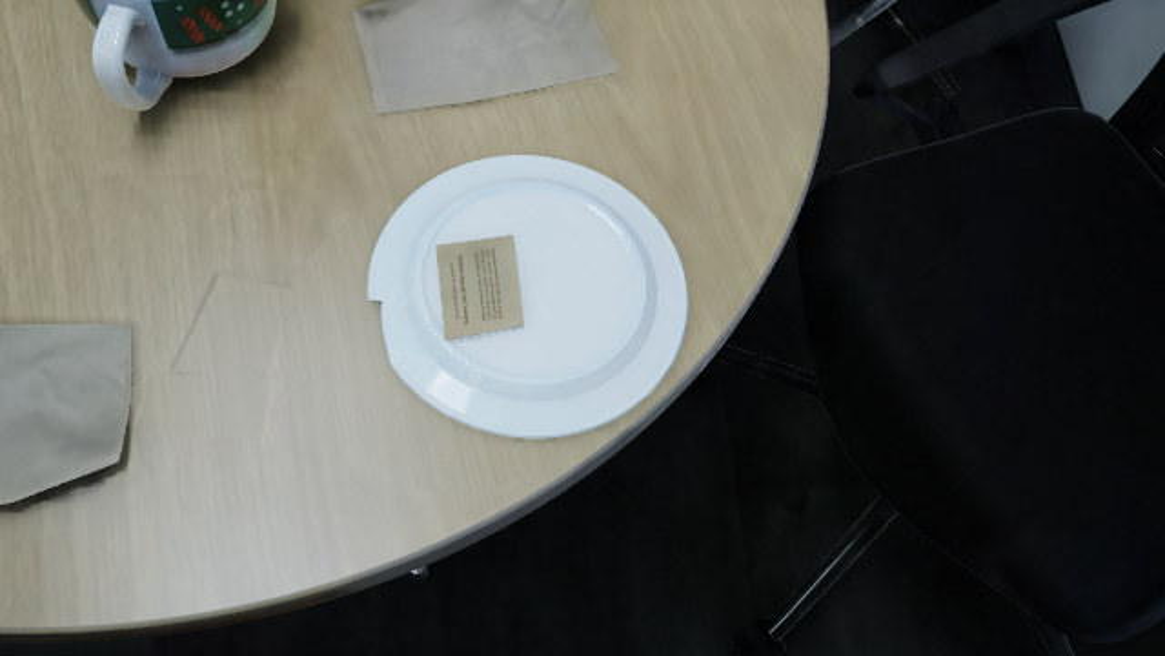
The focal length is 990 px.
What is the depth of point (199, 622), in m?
0.484
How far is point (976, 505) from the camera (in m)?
0.840
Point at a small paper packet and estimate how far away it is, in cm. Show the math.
Position in the image: (476, 285)
Edges: (440, 292), (518, 282)
Apparent span = √((518 - 440)² + (292 - 282)²) = 79 px
Physical span ≈ 4.5 cm
Depth = focal length × physical span / apparent span = 990 × 4.5 / 79 = 56.4 cm
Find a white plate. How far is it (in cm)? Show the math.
Position in the image: (585, 235)
Edges: (385, 344), (675, 247)
Apparent span = √((675 - 385)² + (344 - 247)²) = 306 px
Physical span ≈ 18.4 cm
Depth = focal length × physical span / apparent span = 990 × 18.4 / 306 = 59.5 cm
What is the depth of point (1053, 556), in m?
0.815
